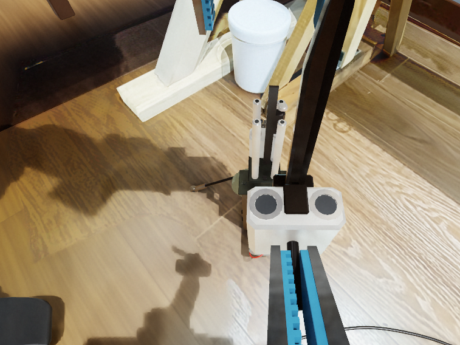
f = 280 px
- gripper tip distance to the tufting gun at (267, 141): 18.5 cm
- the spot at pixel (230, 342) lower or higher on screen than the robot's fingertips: lower
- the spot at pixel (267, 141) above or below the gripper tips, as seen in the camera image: above
